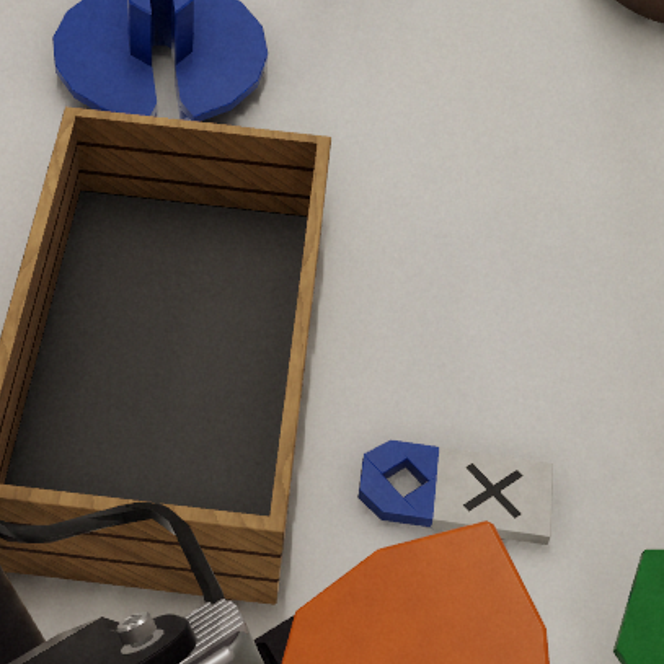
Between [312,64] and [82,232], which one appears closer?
[82,232]

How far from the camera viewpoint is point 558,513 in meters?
0.428

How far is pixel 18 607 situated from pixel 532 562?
0.528ft

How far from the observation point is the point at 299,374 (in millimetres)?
405

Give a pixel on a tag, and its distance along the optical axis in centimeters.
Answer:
[496,498], 42.3 centimeters

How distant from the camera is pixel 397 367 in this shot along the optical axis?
1.493 ft

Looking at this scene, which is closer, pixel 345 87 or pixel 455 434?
pixel 455 434

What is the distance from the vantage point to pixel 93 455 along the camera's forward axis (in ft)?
1.383

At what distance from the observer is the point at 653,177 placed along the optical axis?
1.685 feet

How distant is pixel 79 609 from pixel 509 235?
184 mm

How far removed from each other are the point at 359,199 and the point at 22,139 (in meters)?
0.111

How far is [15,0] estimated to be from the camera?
544mm

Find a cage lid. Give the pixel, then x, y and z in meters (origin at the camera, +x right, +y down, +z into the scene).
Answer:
[230,48], at (-0.034, -0.096, 0.523)

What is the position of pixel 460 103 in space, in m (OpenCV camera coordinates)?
(0.043, -0.077, 0.528)

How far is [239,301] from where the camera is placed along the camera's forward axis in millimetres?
460

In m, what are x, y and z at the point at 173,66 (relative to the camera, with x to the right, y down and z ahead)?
(-0.054, -0.091, 0.529)

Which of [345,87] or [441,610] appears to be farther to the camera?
[345,87]

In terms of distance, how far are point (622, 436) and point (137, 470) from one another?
0.138m

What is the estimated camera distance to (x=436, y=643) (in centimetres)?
18.7
